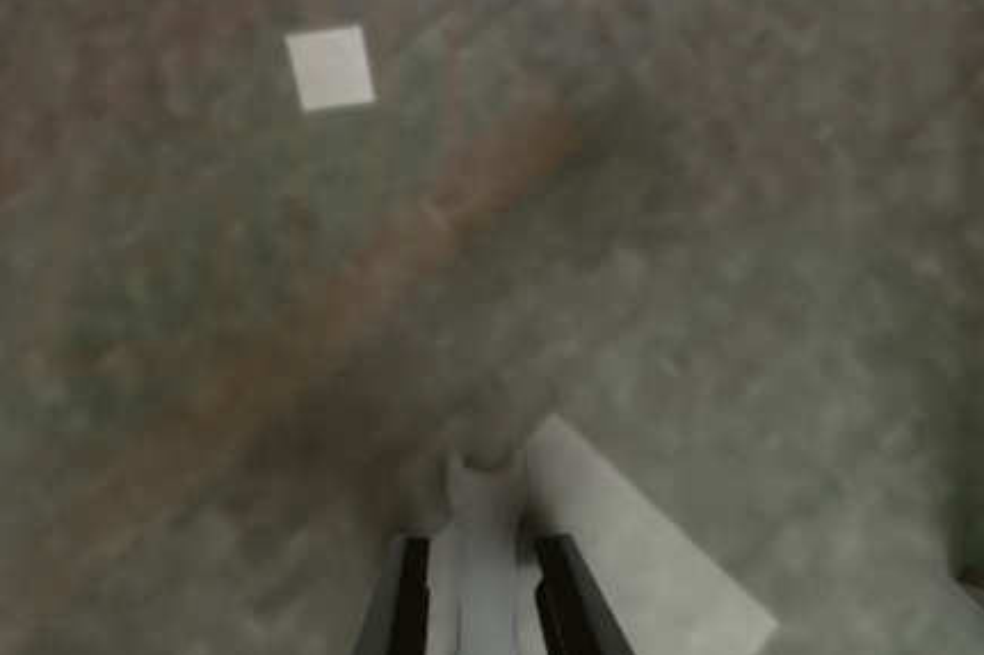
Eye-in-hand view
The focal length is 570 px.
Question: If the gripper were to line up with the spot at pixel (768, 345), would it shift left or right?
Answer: Right.

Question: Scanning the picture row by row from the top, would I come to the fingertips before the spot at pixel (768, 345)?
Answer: No.

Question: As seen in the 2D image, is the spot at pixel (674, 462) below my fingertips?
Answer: No.

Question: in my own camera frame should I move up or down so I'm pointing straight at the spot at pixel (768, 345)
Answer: Up.

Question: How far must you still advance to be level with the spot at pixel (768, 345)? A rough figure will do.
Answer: 1 in.

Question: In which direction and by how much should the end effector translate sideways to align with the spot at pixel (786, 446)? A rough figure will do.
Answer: Right 4 in.

